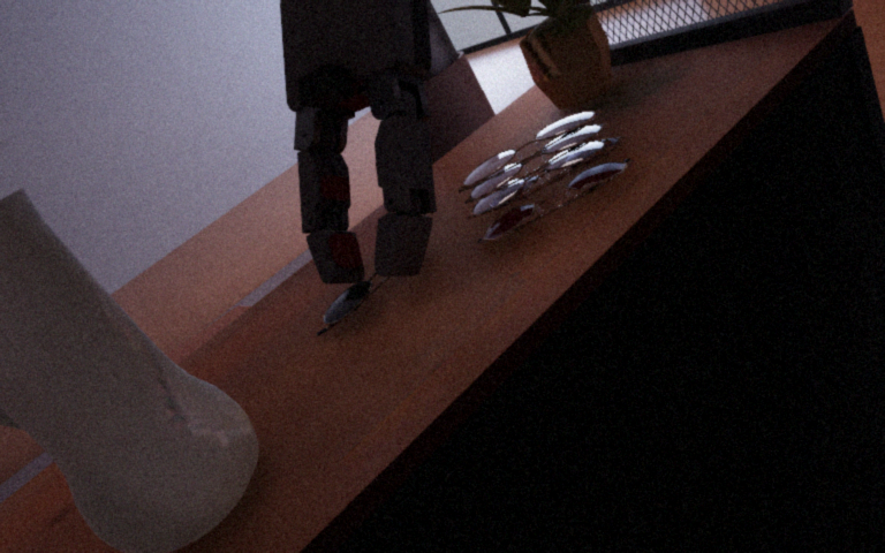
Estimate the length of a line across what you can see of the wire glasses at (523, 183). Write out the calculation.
True span ≈ 12.6 cm
Edges: (472, 210), (608, 139)
Span in pixels = √((608 - 472)² + (210 - 139)²) = 153 px
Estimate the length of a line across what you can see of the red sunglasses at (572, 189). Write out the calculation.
True span ≈ 13.5 cm
Edges: (477, 241), (629, 159)
Span in pixels = √((629 - 477)² + (241 - 159)²) = 173 px
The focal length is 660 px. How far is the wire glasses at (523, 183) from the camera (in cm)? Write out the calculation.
Depth = focal length × true span / span in pixels = 660 × 12.6 / 153 = 54.4 cm
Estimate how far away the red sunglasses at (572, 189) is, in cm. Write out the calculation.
Depth = focal length × true span / span in pixels = 660 × 13.5 / 173 = 51.5 cm
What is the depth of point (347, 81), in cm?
52.2
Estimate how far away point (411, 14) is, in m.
0.507
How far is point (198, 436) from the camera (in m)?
0.370
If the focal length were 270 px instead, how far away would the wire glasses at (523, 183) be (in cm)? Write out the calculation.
Depth = focal length × true span / span in pixels = 270 × 12.6 / 153 = 22.2 cm
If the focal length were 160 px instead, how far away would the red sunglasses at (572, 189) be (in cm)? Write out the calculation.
Depth = focal length × true span / span in pixels = 160 × 13.5 / 173 = 12.5 cm
